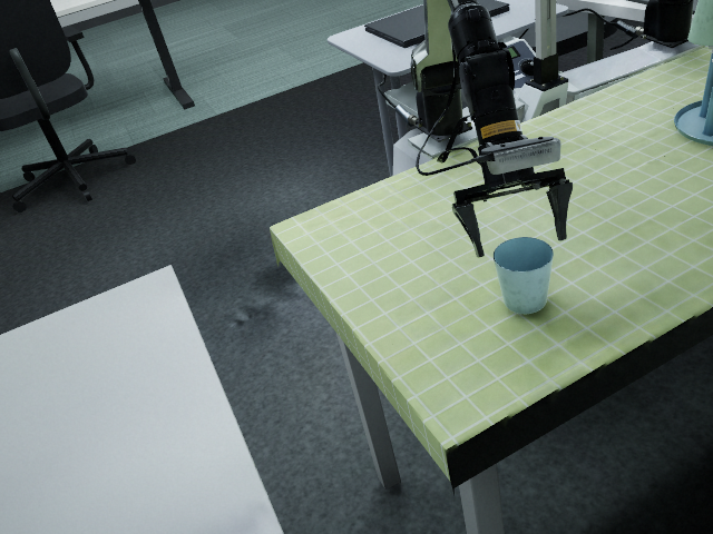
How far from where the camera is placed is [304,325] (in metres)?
2.10

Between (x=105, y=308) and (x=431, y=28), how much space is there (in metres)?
0.73

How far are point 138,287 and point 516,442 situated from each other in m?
0.68

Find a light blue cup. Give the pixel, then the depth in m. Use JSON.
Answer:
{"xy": [529, 296], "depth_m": 0.834}

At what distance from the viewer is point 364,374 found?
1328 mm

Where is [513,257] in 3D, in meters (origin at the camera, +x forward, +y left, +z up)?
(0.877, -0.213, 0.013)

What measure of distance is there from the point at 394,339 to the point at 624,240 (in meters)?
0.38

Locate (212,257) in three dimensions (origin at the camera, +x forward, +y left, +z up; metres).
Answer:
(2.531, 0.568, 0.037)

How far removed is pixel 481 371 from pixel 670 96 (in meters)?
0.81

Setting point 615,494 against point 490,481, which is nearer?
point 490,481

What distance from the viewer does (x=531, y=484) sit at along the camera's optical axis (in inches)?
58.58

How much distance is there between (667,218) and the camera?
968mm

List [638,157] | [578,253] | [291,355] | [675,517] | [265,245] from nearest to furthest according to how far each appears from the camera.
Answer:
[578,253] → [638,157] → [675,517] → [291,355] → [265,245]

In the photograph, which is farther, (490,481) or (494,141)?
(490,481)

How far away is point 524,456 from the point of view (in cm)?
155.0

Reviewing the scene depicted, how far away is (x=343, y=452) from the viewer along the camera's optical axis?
166.3cm

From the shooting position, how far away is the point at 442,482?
1.54 m

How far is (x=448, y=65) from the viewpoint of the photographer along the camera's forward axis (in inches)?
46.60
